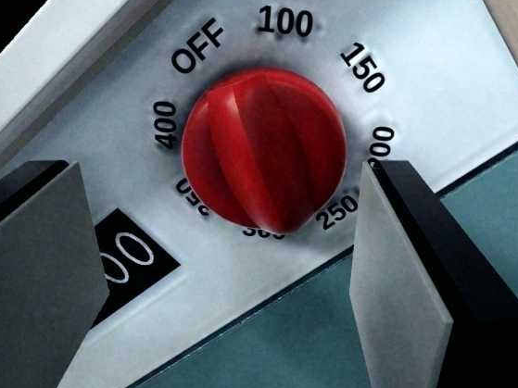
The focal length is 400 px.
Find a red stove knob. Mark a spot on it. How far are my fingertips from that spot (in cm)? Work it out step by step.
Where the fingertips would meet: pixel (227, 224), depth ~ 7.9 cm
Red stove knob: pixel (240, 138), depth ~ 8.0 cm
Forward = object depth - fingertip depth = 8.0 - 7.9 = 0.1 cm
Right of the fingertips ~ 0.2 cm
Down from the fingertips ~ -1.7 cm
Distance = sqrt(forward**2 + right**2 + down**2) = sqrt(0.1**2 + 0.2**2 + (-1.7)**2) = 1.7 cm
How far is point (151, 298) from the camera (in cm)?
11.9
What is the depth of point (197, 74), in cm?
9.0
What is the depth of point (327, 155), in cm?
8.8
